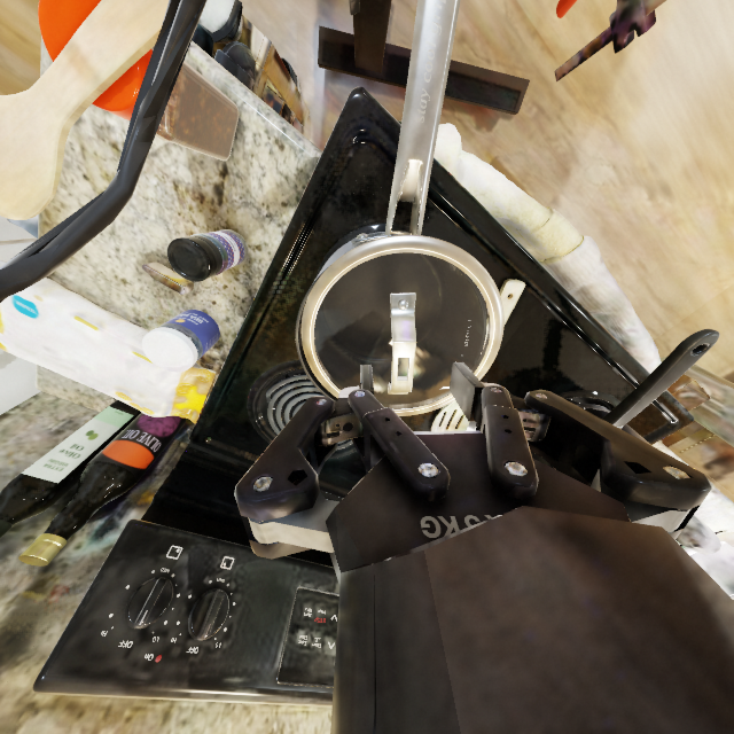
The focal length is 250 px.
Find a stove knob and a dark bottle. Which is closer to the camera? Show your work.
Stove knob: pixel (146, 599), depth ≈ 30.9 cm
Dark bottle: pixel (107, 476), depth ≈ 37.3 cm
Depths: 30.9 < 37.3
Answer: stove knob
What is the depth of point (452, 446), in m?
0.093
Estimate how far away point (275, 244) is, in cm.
35.4
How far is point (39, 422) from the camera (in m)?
0.447
